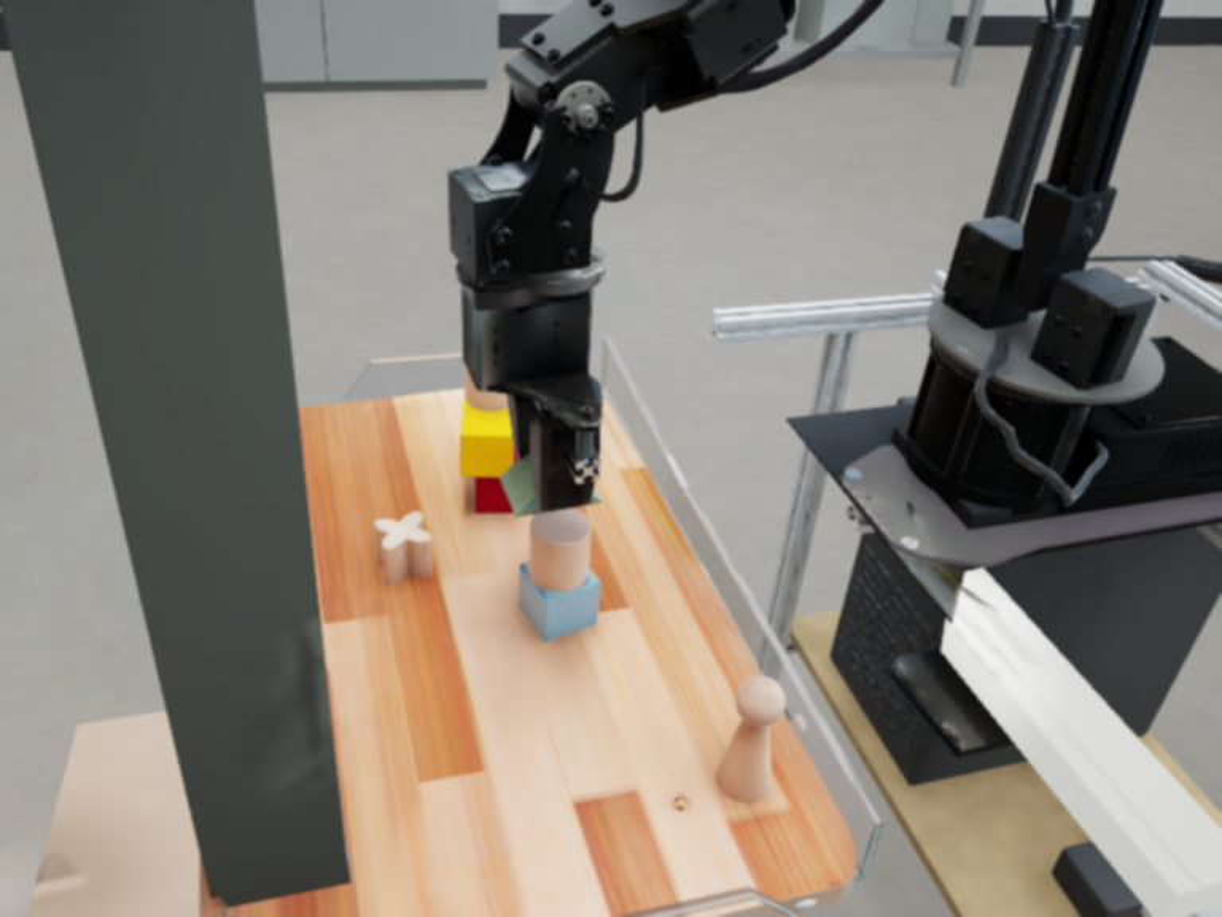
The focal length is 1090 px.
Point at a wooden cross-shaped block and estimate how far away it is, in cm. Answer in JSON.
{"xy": [409, 556], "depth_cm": 55.9}
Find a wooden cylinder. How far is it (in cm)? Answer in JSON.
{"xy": [552, 564], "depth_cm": 51.2}
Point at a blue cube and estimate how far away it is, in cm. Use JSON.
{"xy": [535, 600], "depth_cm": 53.0}
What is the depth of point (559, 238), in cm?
39.2
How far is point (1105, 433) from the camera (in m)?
0.580
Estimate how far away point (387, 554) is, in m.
0.547
